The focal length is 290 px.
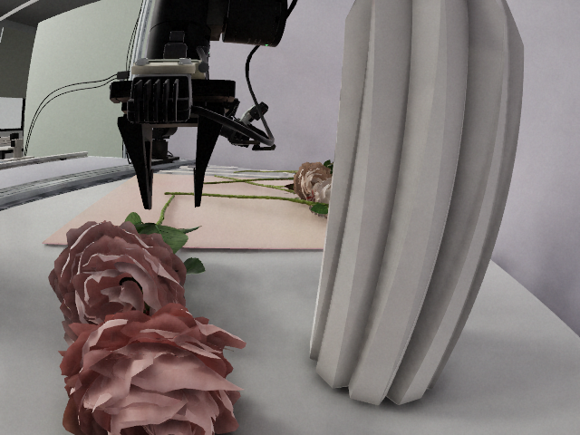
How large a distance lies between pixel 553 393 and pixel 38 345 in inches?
11.69

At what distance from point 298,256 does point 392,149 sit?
0.674ft

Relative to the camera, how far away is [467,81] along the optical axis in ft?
0.26

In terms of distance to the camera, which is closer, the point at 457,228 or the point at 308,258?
the point at 457,228

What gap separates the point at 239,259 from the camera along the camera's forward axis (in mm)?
266

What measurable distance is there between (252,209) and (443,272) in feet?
1.21

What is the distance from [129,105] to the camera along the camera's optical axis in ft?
0.42

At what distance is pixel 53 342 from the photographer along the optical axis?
11.4 cm

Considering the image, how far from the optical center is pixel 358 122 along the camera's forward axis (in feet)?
0.36

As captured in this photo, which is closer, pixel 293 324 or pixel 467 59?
pixel 467 59

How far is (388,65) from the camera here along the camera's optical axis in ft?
0.29

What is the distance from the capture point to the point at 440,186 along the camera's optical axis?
0.280 ft

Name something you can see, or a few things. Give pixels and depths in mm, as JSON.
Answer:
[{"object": "dusty pink peony spray", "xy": [160, 380], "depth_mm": 66}, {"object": "white vase", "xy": [422, 271], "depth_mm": 93}, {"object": "pale flower stem", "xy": [318, 180], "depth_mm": 466}]

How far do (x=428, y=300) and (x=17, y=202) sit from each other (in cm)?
57.6

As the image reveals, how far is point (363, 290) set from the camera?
0.11 metres

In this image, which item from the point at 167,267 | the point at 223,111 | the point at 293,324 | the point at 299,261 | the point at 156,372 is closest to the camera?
the point at 156,372

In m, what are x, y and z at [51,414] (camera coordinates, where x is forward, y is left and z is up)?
(0.073, 0.101, -0.083)

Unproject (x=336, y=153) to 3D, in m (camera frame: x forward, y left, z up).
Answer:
(0.120, -0.020, 0.027)
